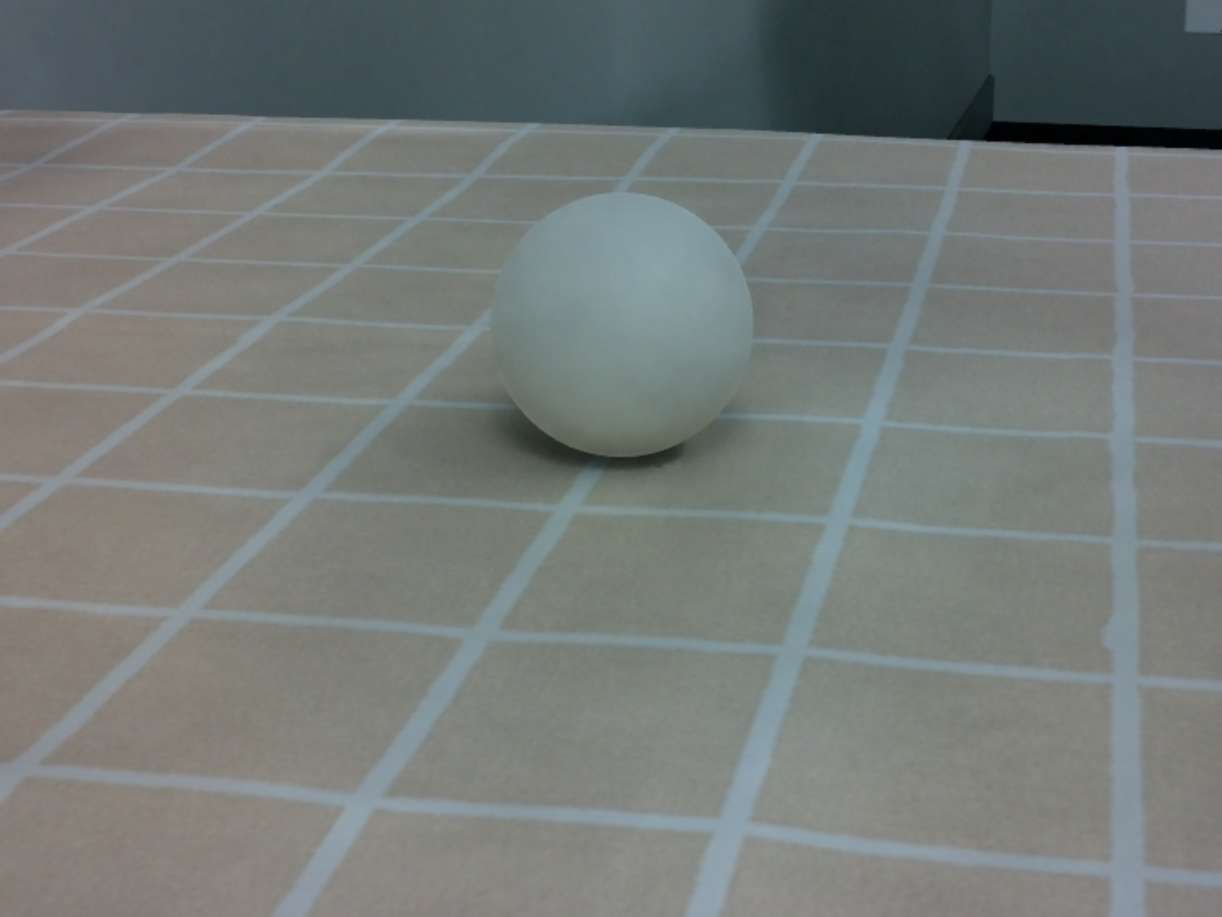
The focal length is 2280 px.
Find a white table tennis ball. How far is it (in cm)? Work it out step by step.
Location: (610, 373)
Edge pixels: (621, 193), (621, 456)
Size in pixels = 456 − 193 = 263 px
True size ≈ 3.9 cm
Depth = focal length × true size ÷ size in pixels = 2280 × 3.9 ÷ 263 = 33.8 cm
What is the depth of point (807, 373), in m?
0.395
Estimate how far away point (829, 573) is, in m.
0.302
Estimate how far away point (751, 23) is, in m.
2.309
